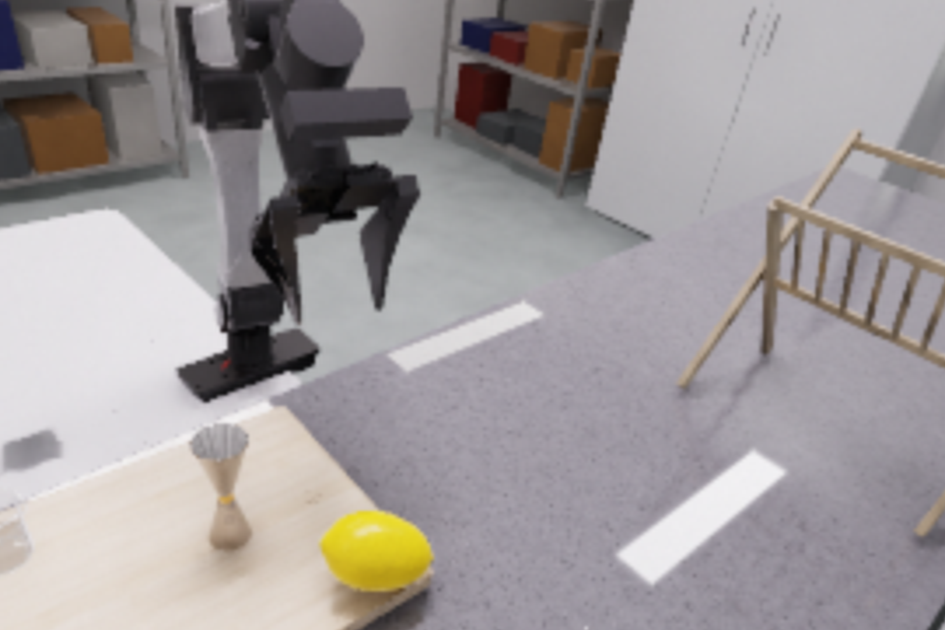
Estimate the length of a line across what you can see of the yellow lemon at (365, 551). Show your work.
Real span ~ 8.9 cm
Edge pixels: (322, 551), (430, 551)
Apparent span = 430 - 322 = 108 px
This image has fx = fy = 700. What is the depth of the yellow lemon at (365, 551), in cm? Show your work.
Distance = focal length * real span / apparent span = 700 * 8.9 / 108 = 57.7 cm
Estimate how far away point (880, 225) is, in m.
1.463
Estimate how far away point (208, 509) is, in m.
0.657
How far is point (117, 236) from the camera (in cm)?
132.2
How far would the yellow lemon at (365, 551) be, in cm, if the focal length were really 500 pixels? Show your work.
Distance = focal length * real span / apparent span = 500 * 8.9 / 108 = 41.2 cm
